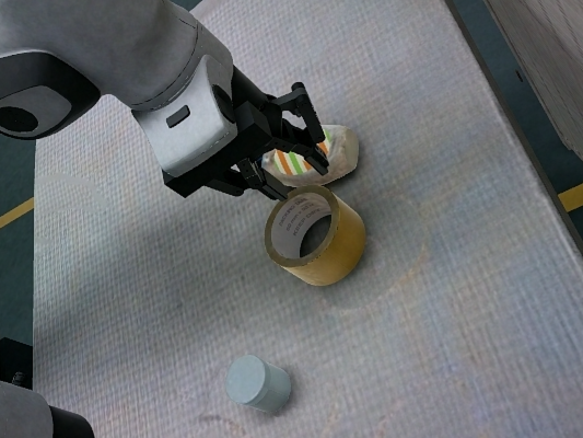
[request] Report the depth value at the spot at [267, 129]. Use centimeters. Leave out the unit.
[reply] 58.9
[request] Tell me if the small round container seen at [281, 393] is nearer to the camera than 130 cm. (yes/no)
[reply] Yes
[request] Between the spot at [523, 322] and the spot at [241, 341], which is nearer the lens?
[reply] spot at [523, 322]
